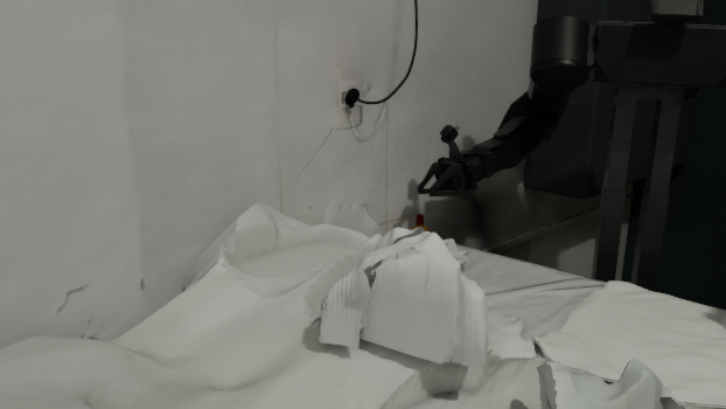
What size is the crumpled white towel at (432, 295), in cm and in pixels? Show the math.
Actual size ≈ 19.7 cm
Edges: (339, 279), (486, 305)
Apparent size = √((486 − 339)² + (305 − 279)²) = 149 px
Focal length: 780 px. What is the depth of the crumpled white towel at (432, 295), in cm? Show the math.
Depth = focal length × actual size / apparent size = 780 × 19.7 / 149 = 103.1 cm
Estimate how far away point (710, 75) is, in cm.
152.0
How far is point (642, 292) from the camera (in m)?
1.539
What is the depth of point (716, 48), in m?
1.503
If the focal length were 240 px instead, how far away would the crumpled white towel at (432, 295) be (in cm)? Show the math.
Depth = focal length × actual size / apparent size = 240 × 19.7 / 149 = 31.7 cm
